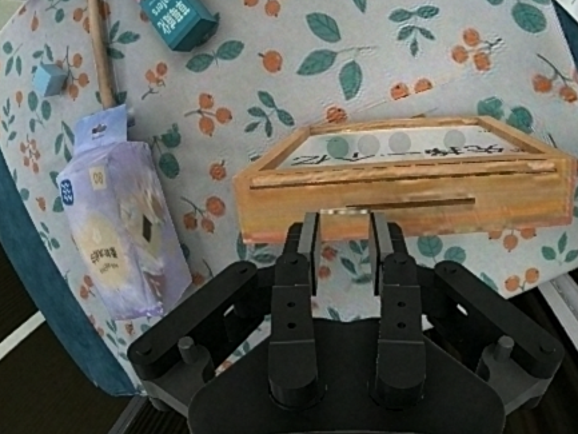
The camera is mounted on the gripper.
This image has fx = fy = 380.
1. How much distance separates the camera from the wooden rolling pin at pixel 95,7 in centimetres?
42.3 centimeters.
2. Determine whether the spot at 200,371 or the purple tissue pack at pixel 139,261 is closer to the camera.
The spot at 200,371.
3. Ranking the spot at 38,72 and the spot at 431,374 by distance from the camera, which comes out farther?
The spot at 38,72.
4. Range to the spot at 551,191 in centimetres?
19.5 centimeters.
5. Quick one: depth of the spot at 450,231 in centimetres?
22.0 centimeters.
6. Give the depth of the spot at 331,397 relative to the camera. In centimetres, please.
9.0 centimeters.
7. Depth to the spot at 196,8, please. In centimetres, please.
37.7 centimeters.
8. Work out how far the wooden rolling pin at pixel 95,7 is from the purple tissue pack at pixel 139,261. In centimetres, please.
34.1 centimeters.
